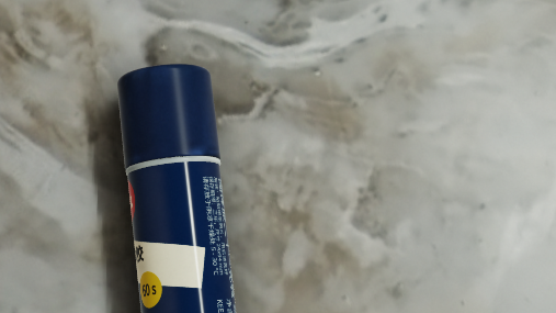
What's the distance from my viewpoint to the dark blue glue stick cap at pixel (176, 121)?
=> 0.303 m
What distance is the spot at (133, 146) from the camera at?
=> 0.306 m
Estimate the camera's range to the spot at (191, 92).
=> 0.307 m
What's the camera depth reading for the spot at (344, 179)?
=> 0.333 m
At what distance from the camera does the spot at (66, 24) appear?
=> 0.331 m
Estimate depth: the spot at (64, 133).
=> 0.326 m
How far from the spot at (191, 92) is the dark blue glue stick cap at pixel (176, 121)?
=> 0.009 m
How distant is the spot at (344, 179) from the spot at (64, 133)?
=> 0.081 m
